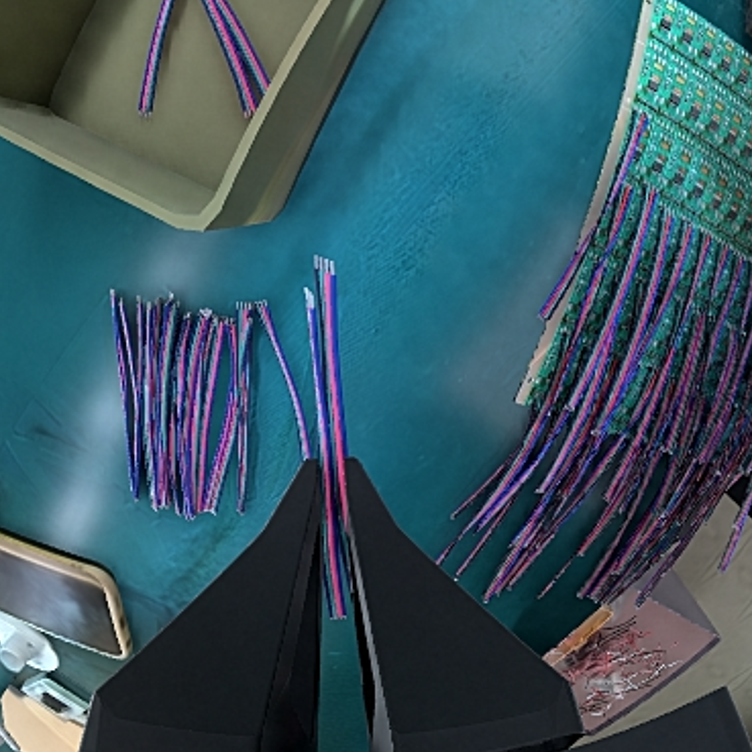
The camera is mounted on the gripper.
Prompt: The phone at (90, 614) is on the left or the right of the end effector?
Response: Left.

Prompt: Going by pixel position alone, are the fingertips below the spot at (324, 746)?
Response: No.

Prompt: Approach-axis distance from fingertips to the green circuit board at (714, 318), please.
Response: 6.6cm.

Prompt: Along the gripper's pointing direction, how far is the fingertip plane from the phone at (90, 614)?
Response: 4.1cm.

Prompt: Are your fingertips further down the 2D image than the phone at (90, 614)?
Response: No.

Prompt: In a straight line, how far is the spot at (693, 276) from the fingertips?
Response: 17.2cm.

